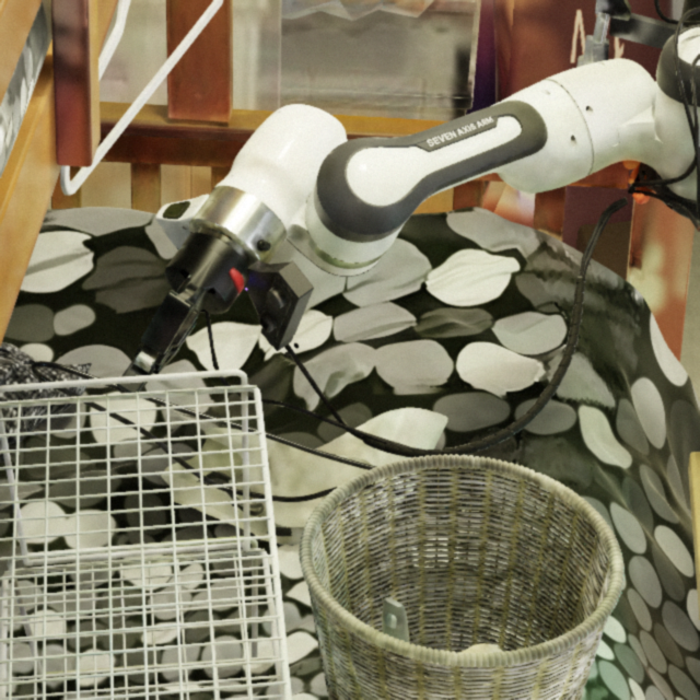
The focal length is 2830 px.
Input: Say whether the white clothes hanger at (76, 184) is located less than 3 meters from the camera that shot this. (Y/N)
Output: Y
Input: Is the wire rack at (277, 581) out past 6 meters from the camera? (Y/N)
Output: N
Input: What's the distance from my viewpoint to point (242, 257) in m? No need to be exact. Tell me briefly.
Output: Looks like 2.8 meters.
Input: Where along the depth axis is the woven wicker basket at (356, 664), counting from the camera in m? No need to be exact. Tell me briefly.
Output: About 2.4 meters from the camera.
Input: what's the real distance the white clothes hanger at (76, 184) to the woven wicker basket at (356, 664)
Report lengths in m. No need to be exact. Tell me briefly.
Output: About 0.5 meters.
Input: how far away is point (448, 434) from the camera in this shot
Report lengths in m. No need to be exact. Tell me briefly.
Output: That's 3.1 meters.
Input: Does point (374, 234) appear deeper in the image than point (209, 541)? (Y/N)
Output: Y
